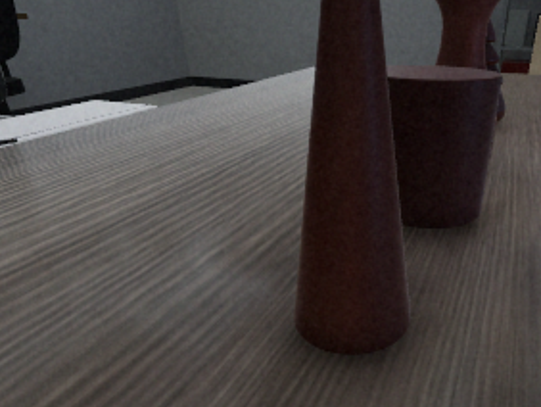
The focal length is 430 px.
Now find how far the slender reddish-brown cone near (363, 263) is from pixel (282, 239).
=> 5.3 centimeters
At what distance from the camera does pixel (334, 93) appear?
=> 6.5 centimeters
What is the distance between pixel (139, 346) and pixel (39, 154), measured point to point?
=> 15.5 centimeters
